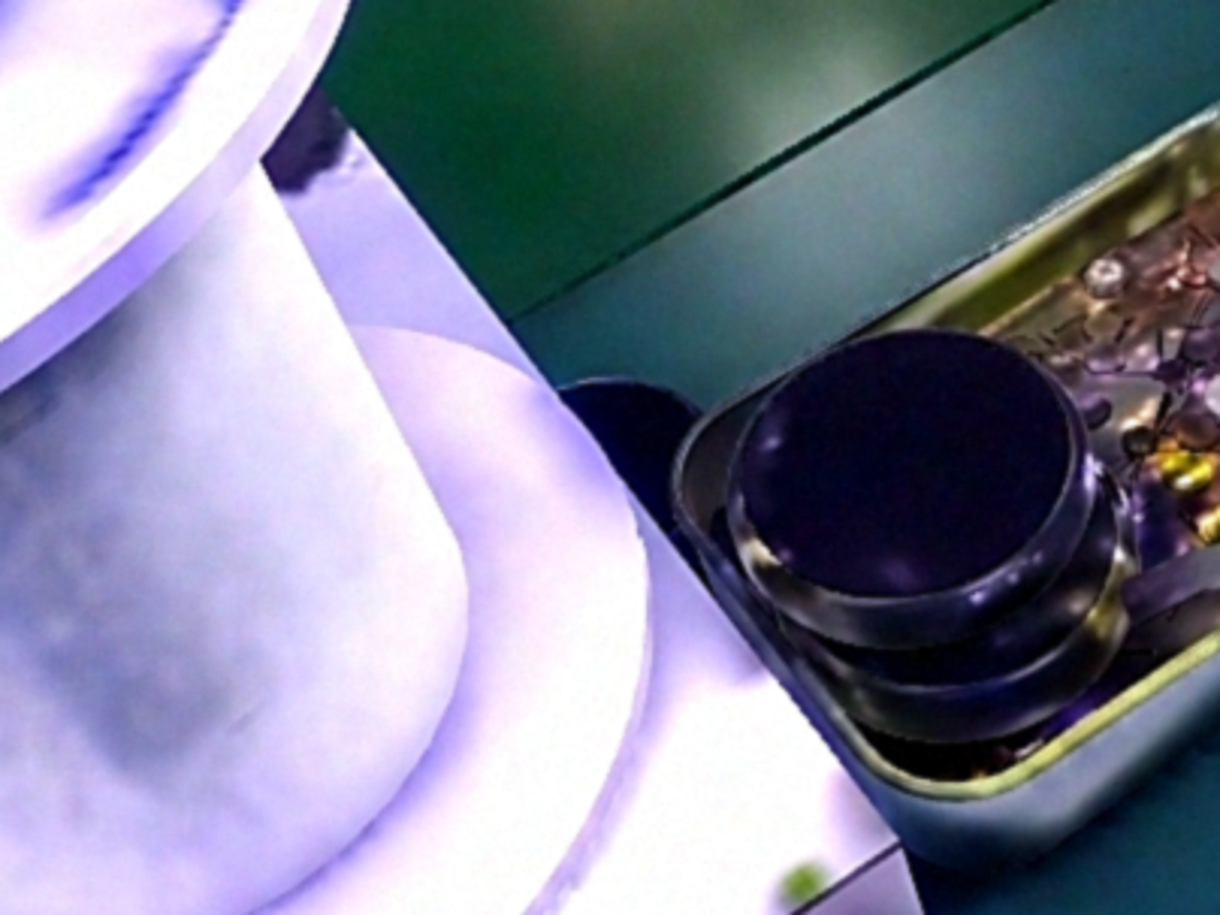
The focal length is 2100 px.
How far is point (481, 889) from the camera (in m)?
0.12
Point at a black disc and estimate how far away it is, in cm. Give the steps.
Pixel: (946, 490)
Endpoints: (736, 546), (1087, 429)
Size in pixels = sqrt((1087 - 736)^2 + (546 - 429)^2) = 370 px
True size ≈ 3.6 cm
Depth = focal length * true size / size in pixels = 2100 * 3.6 / 370 = 20.4 cm
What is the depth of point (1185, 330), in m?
0.24
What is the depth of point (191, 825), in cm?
11.9
